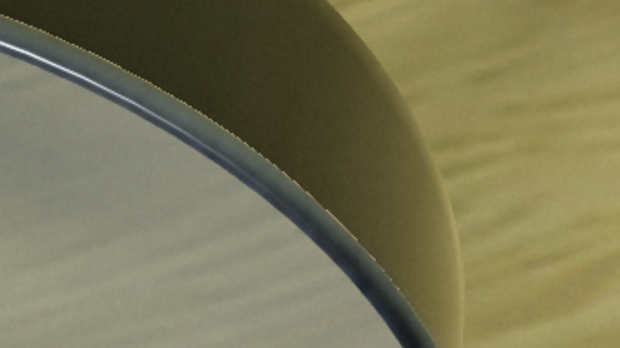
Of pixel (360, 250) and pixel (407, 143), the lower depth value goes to pixel (360, 250).
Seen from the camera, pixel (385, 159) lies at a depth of 0.17 m.
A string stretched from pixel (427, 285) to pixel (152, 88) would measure 0.04 m.
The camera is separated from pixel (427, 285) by 0.17 m.
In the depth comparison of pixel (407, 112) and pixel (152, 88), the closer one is pixel (152, 88).
